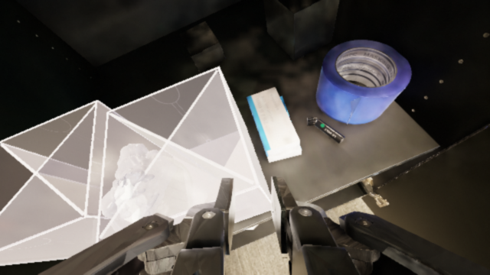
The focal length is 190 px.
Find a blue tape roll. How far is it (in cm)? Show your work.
Position in the image: (345, 106)
Opposite edges: (327, 52), (387, 106)
Span in pixels = √((387 − 327)² + (106 − 52)²) = 81 px
Physical span ≈ 11.8 cm
Depth = focal length × physical span / span in pixels = 190 × 11.8 / 81 = 27.7 cm
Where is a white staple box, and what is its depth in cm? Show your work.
Position in the image: (295, 150)
Opposite edges: (268, 161), (301, 149)
Span in pixels = √((301 − 268)² + (161 − 149)²) = 35 px
Physical span ≈ 5.5 cm
Depth = focal length × physical span / span in pixels = 190 × 5.5 / 35 = 29.9 cm
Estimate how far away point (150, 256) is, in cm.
6.2
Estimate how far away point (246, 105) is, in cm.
38.7
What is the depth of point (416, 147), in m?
0.283
